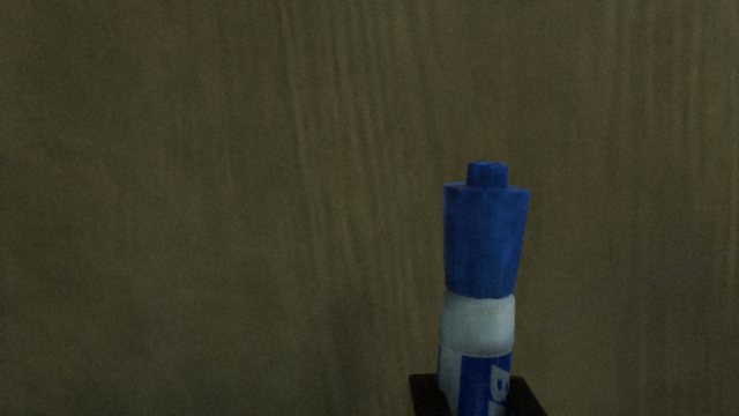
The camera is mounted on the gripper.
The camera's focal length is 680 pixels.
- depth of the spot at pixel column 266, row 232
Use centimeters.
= 24.6
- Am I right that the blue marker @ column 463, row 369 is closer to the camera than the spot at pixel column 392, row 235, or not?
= yes
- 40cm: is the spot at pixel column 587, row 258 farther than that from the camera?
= no
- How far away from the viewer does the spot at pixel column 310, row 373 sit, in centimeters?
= 25.6
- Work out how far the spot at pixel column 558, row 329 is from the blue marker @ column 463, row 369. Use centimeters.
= 11.9
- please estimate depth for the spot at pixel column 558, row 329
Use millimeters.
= 253
